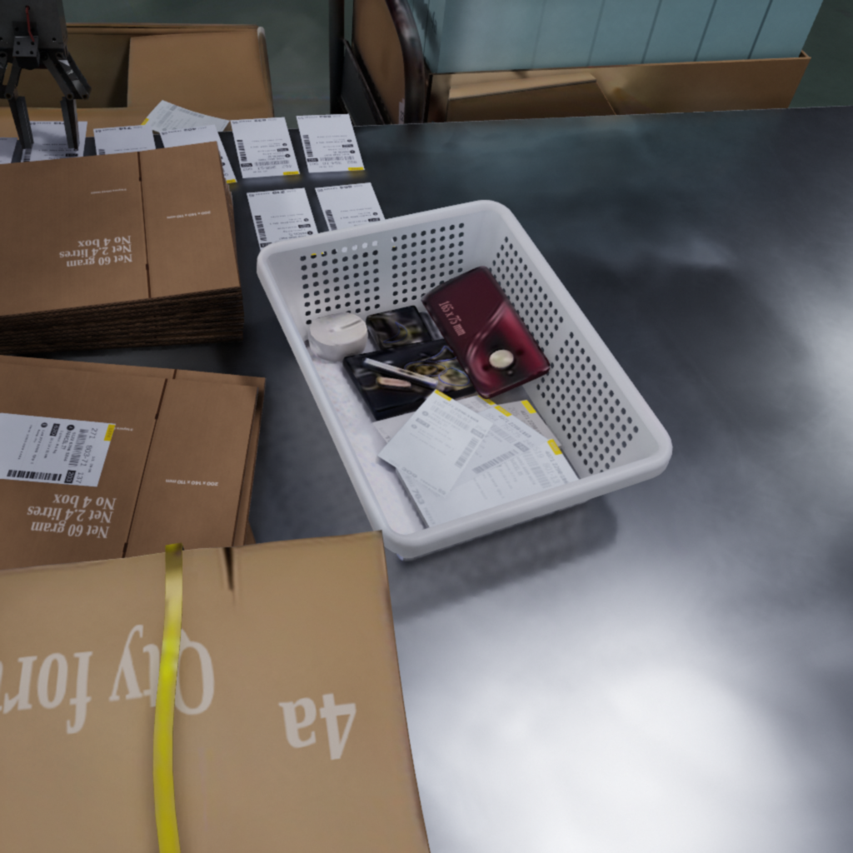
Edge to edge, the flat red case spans 86 mm.
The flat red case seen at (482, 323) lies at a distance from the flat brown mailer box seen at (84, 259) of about 448 mm.
